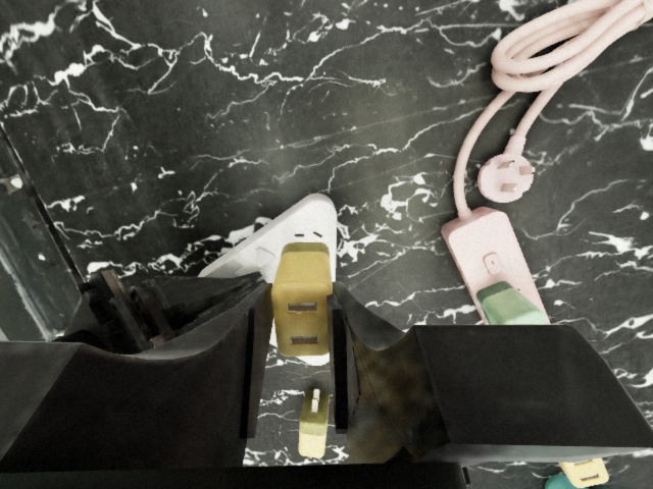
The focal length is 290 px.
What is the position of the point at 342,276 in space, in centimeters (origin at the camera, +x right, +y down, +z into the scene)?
(1.5, 3.0, 26.6)

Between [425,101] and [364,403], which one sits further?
[425,101]

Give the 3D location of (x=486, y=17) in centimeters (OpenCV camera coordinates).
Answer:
(10.9, -15.5, 19.6)

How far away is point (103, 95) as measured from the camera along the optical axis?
0.24 metres

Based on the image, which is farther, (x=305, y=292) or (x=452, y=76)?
(x=452, y=76)

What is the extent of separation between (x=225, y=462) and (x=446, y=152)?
0.23 metres

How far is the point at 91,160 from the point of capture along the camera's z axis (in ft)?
0.83

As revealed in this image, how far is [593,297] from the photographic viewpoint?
9.84 inches

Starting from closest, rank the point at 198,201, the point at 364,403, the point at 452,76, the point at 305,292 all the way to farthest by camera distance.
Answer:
the point at 364,403, the point at 305,292, the point at 452,76, the point at 198,201

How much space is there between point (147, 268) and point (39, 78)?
177mm

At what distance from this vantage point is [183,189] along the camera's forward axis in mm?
255

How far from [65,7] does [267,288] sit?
0.916 feet

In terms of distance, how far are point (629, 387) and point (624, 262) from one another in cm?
13.3

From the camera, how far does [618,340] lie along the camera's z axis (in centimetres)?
26.0

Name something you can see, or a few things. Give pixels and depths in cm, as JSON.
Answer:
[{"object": "pink power strip", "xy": [469, 234], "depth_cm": 21.5}, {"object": "coiled pink cable", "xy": [525, 41], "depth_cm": 19.1}, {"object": "yellow plug", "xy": [308, 268], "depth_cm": 13.1}]

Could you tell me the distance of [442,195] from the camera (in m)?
0.23

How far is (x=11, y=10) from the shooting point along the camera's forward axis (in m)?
0.22

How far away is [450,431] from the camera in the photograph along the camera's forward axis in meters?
0.03
